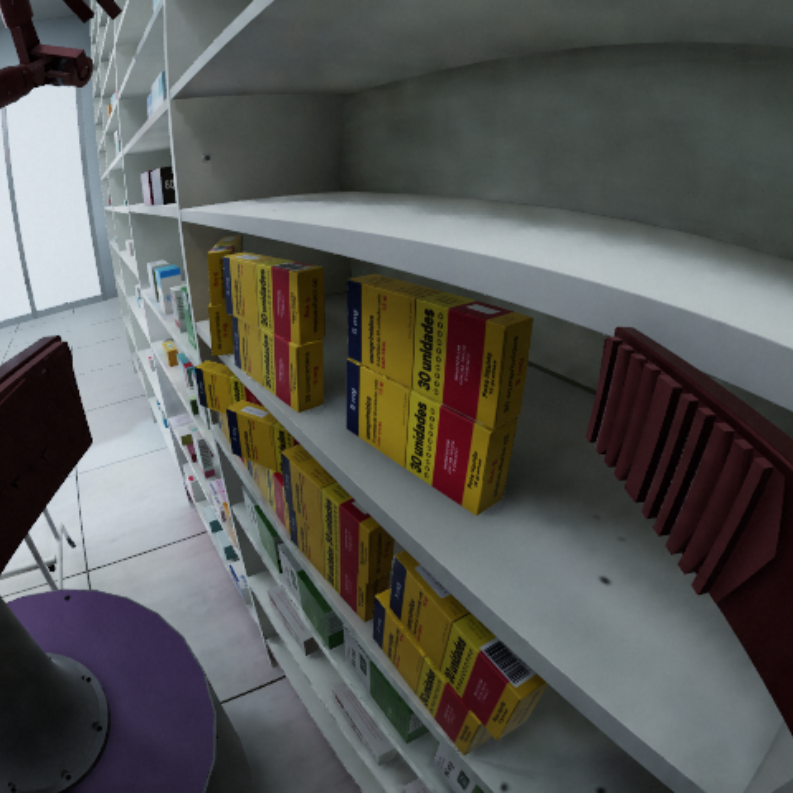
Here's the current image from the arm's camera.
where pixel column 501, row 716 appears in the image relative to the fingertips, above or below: below
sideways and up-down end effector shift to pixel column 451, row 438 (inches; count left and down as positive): -2.3, +3.8
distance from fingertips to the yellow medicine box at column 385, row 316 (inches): 7.7
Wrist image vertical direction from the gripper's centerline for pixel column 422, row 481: down
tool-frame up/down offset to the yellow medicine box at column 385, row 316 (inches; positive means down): +1.8
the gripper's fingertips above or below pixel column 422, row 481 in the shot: above
